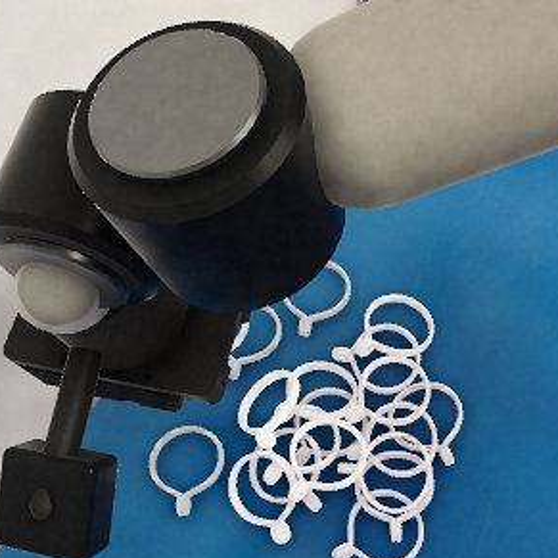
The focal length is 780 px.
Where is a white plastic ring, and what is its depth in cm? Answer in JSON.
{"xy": [165, 438], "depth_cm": 47.5}
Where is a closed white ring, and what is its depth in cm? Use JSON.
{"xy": [298, 489], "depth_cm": 42.8}
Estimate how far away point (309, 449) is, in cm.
46.0
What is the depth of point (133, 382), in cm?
33.9
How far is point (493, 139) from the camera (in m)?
0.206
